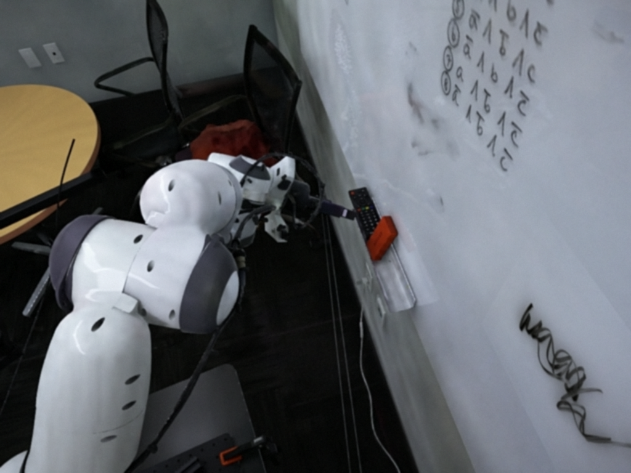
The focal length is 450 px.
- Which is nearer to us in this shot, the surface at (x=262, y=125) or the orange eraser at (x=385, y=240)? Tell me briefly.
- The orange eraser at (x=385, y=240), it seems.
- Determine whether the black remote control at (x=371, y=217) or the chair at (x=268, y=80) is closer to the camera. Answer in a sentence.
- The black remote control is in front.
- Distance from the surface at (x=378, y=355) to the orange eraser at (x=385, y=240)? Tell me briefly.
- Looks like 0.93 m.
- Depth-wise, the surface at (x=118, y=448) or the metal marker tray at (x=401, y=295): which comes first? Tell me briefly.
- The surface at (x=118, y=448), I think.
